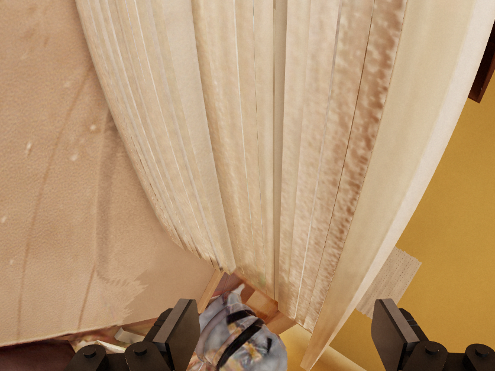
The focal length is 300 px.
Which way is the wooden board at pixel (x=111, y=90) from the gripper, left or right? left
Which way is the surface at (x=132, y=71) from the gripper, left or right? left
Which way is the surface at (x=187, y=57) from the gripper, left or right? left
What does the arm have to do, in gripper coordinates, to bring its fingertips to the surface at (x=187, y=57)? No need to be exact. 2 inches to the left, 5 inches up and 1 inch forward
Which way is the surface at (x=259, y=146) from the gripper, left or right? left
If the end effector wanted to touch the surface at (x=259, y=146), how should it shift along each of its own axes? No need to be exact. 1 inch to the left, 3 inches up, 1 inch forward
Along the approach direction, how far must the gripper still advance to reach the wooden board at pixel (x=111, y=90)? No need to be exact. 3 inches
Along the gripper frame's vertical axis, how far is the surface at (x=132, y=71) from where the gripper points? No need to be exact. 5 inches up
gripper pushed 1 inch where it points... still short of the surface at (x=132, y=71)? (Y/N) Y
